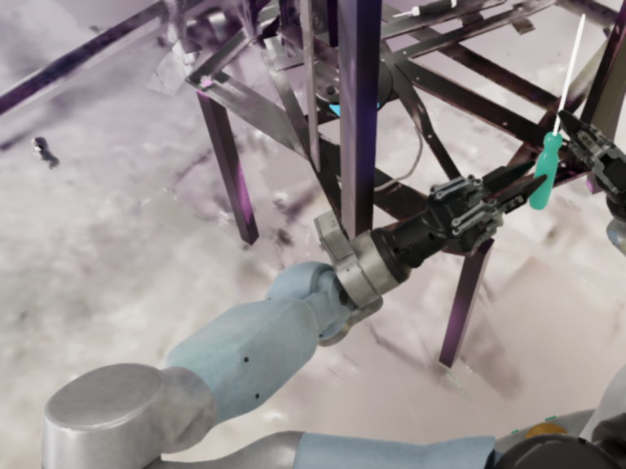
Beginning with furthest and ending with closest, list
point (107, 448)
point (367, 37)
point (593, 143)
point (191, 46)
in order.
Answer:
point (191, 46) > point (593, 143) > point (367, 37) > point (107, 448)

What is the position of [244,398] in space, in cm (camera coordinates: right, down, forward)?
(-6.3, 15.2, 73.6)

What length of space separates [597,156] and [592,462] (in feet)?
1.375

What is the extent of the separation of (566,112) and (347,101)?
0.232 metres

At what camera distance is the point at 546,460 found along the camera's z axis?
0.549 metres

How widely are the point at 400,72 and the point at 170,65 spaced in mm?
856

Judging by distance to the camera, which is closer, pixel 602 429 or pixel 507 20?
pixel 602 429

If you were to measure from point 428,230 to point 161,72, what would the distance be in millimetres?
1207

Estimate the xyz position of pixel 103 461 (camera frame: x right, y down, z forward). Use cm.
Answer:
(-15.5, 16.8, 58.9)

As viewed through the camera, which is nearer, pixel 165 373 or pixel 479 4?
pixel 165 373

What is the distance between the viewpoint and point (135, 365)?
668mm

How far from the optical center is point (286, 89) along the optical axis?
1217 millimetres

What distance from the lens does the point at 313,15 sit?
1.219m

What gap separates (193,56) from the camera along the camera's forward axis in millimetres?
1952

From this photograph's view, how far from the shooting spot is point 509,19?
1.274 metres

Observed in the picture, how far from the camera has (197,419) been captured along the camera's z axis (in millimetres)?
691

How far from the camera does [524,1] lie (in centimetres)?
129.0

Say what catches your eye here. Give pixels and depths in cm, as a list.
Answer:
- green handled screwdriver [552, 142]: 85.9 cm
